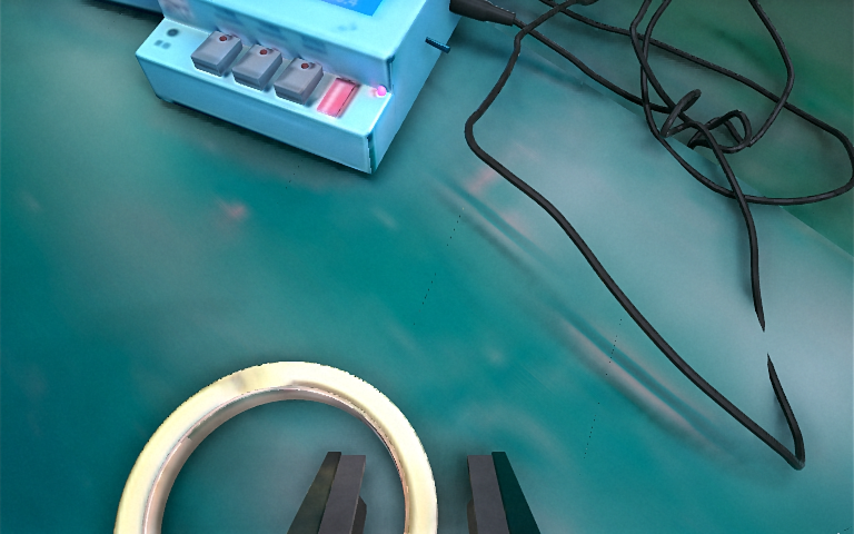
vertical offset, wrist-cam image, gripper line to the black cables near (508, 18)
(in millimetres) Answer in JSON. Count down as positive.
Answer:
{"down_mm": -157}
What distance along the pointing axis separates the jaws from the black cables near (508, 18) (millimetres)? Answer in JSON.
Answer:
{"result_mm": 90}
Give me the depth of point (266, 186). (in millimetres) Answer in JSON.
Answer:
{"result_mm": 260}
